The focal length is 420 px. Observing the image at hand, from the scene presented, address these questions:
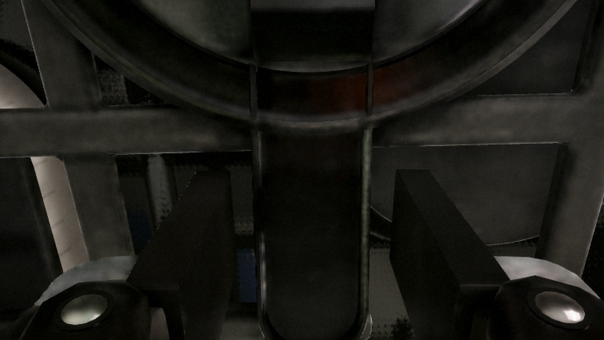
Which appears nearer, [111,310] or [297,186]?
[111,310]

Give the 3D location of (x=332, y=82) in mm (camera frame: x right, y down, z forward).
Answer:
(5, -16, 75)

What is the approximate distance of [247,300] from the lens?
0.576ft

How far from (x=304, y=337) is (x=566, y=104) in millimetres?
70

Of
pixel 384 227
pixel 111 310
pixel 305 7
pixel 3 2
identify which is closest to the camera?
pixel 111 310

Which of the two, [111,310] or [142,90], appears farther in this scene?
[142,90]

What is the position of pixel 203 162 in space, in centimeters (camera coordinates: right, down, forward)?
(-3.6, -0.3, 15.2)

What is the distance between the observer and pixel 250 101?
76mm

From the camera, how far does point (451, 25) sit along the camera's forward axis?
0.07m

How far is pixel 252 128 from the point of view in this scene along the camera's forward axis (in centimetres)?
7.5

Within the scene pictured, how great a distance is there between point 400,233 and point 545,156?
2.72 inches

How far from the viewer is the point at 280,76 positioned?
0.247 ft

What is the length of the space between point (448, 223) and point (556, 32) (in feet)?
0.26

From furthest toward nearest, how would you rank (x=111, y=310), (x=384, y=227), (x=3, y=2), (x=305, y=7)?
(x=384, y=227), (x=3, y=2), (x=305, y=7), (x=111, y=310)

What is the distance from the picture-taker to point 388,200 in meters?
0.13

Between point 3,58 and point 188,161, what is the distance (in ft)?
0.21

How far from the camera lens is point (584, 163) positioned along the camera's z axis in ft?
0.28

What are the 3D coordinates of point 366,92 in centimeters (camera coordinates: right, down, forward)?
(1.2, -1.4, 7.6)

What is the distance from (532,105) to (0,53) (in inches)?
5.90

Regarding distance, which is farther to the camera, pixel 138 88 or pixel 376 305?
pixel 376 305

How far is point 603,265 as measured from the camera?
169 mm

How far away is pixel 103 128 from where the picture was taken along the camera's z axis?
81 millimetres

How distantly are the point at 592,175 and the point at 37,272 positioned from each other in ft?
0.51
